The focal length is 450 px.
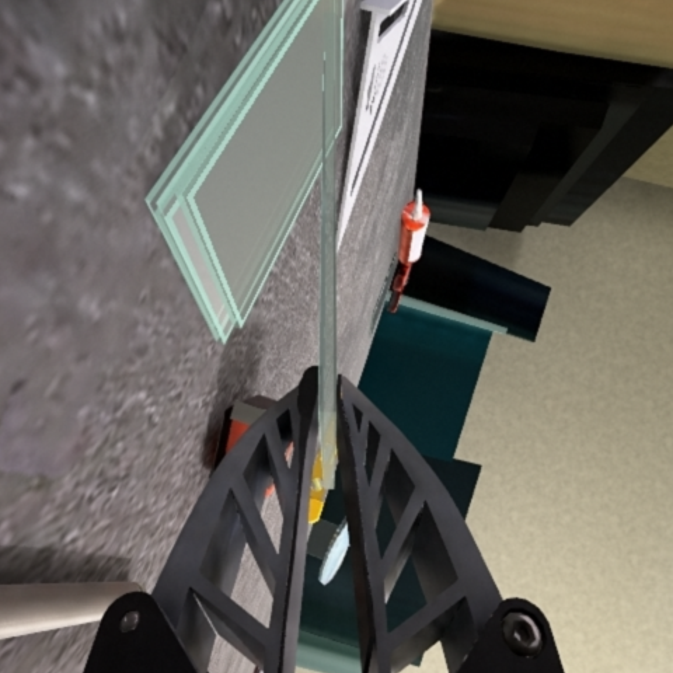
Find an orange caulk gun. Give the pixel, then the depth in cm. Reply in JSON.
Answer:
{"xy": [410, 236], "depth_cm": 94.9}

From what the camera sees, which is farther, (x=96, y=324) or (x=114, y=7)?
(x=96, y=324)

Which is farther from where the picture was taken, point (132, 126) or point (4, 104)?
point (132, 126)

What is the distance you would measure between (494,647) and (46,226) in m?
0.123

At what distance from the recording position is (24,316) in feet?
0.359

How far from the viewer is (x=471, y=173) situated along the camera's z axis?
1868mm

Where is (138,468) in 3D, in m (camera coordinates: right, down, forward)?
(-0.083, 0.055, 0.187)

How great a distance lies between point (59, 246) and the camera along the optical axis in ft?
0.372

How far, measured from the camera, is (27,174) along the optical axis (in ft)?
0.325

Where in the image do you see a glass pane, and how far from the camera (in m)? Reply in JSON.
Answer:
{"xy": [265, 41], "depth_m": 0.174}

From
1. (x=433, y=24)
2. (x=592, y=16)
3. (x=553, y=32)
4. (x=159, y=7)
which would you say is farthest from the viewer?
(x=433, y=24)

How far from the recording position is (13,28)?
87mm

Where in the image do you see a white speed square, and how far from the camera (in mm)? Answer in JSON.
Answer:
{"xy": [384, 63], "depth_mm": 346}

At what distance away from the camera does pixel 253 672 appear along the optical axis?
2.882ft

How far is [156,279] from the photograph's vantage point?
159 mm

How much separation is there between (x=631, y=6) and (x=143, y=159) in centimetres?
175.2

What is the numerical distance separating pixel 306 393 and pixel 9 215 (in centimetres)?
7.6

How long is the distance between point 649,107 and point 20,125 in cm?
201.5

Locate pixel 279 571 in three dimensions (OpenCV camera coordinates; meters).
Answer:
(-0.009, 0.038, 0.072)

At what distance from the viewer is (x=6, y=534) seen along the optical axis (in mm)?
126
